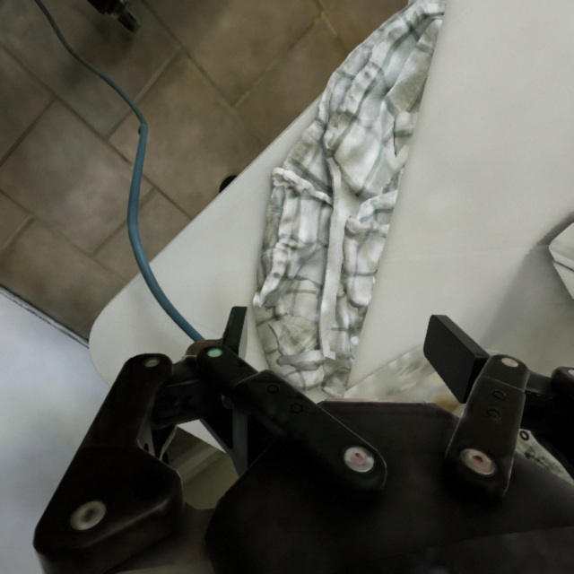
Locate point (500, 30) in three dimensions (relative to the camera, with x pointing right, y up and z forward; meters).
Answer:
(0.155, 0.185, 0.245)

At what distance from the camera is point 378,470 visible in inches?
2.64

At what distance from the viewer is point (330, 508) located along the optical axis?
2.58 inches

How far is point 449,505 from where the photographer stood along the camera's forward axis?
6.8 centimetres

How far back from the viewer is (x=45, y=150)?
896 millimetres

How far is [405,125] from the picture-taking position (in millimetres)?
263

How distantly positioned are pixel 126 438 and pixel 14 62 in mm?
1104

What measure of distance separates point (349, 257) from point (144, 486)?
260mm

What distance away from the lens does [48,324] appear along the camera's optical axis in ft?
3.361

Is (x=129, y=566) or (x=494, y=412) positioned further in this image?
(x=494, y=412)

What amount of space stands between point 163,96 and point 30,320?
73.4cm

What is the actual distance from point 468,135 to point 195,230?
238 millimetres

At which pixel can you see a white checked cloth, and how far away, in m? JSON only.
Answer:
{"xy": [372, 132], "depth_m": 0.260}

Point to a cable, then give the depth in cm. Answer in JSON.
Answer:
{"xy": [134, 186], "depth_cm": 33.1}

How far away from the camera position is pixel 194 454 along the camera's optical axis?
153.9 centimetres

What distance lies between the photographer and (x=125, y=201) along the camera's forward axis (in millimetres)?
982

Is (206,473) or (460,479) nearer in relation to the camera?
(460,479)

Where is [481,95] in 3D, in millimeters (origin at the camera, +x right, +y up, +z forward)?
(151, 149, 264)

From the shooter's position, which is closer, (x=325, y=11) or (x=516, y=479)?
(x=516, y=479)
